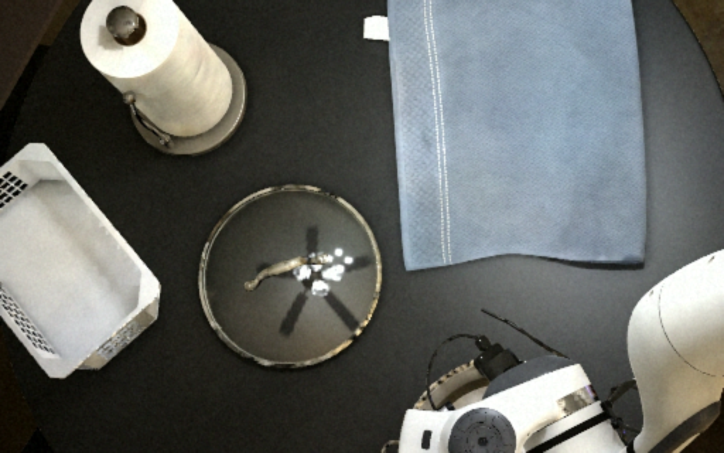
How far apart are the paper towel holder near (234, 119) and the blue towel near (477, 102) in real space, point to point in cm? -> About 34 cm.
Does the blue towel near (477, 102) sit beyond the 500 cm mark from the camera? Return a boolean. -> False
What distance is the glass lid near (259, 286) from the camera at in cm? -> About 233 cm.
